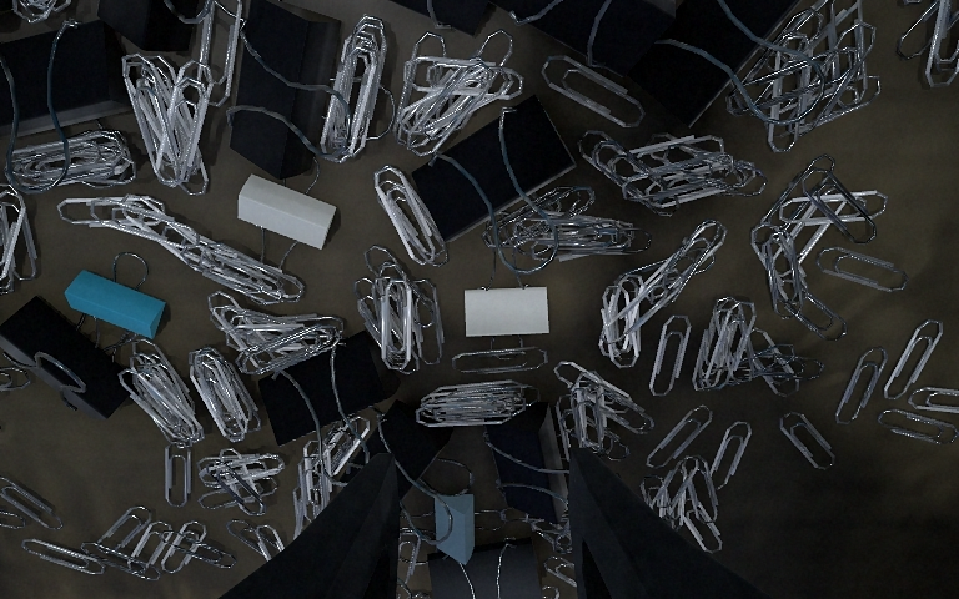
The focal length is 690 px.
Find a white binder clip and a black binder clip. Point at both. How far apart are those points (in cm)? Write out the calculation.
White binder clip: pixel (516, 318), depth: about 16.6 cm
Black binder clip: pixel (686, 58), depth: about 13.8 cm
Difference across the image: about 6.2 cm
Depth difference = 16.6 - 13.8 = 2.8 cm
Distance = sqrt(difference across the image^2 + depth difference^2) = sqrt(6.2^2 + 2.8^2) = 6.8 cm
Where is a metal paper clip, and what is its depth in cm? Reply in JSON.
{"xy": [324, 487], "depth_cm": 18.9}
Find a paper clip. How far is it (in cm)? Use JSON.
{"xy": [772, 276], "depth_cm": 16.4}
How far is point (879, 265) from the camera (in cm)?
16.5
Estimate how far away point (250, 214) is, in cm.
15.5
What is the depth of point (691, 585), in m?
0.068
